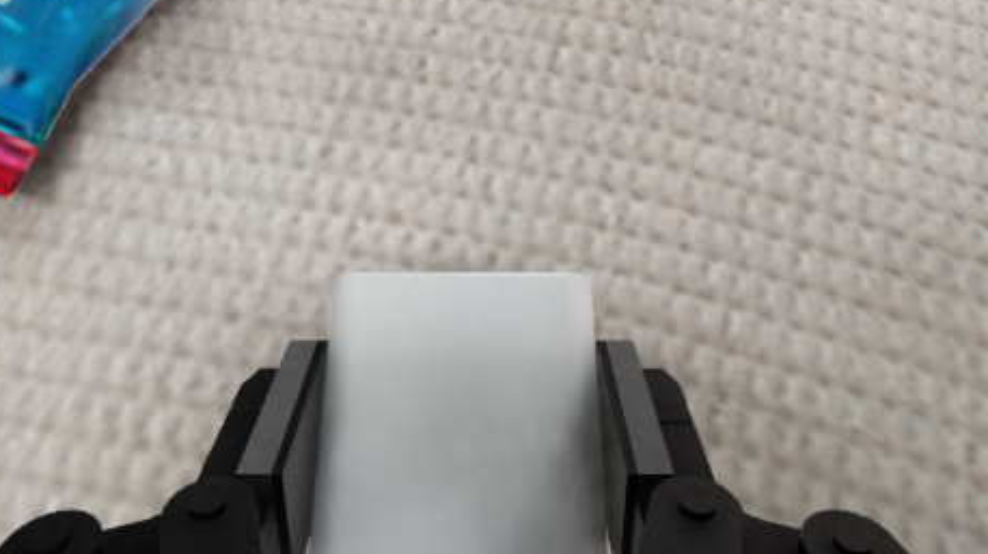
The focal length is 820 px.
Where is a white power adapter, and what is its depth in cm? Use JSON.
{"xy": [495, 376], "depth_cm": 14.1}
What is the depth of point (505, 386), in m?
0.140
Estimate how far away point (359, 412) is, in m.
0.138
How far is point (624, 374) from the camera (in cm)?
13.8
